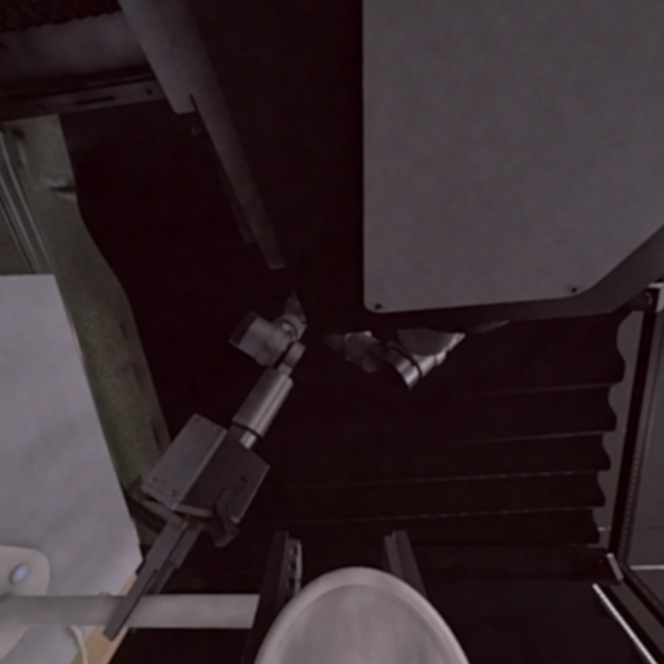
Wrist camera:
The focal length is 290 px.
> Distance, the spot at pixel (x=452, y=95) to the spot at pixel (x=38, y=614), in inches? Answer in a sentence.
It comes to 19.6 inches.
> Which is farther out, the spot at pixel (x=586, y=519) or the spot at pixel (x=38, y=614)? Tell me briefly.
The spot at pixel (x=586, y=519), by depth.
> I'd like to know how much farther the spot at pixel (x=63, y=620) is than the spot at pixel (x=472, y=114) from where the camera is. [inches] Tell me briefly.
6.9 inches.
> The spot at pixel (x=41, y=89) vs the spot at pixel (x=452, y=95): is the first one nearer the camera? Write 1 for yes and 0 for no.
0
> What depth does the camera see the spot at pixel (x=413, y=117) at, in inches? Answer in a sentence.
That's 3.7 inches.
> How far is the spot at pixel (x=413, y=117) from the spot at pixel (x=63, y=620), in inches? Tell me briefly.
Just about 18.6 inches.
